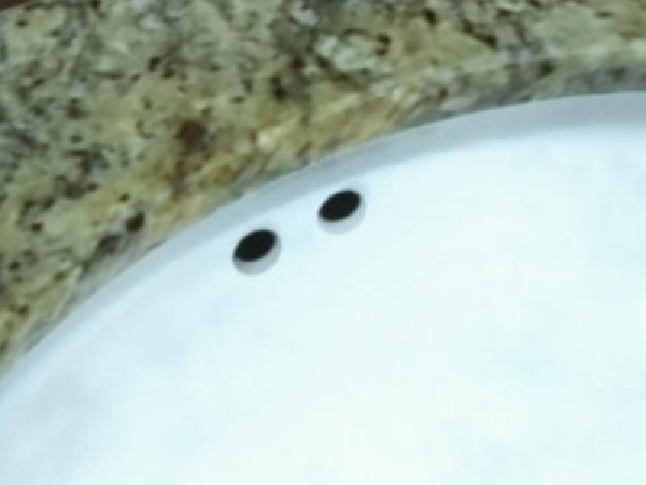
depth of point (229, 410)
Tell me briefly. That's 376 millimeters.
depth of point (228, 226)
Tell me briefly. That's 366 millimeters.
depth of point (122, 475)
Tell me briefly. That's 357 millimeters.
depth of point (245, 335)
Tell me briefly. That's 379 millimeters.
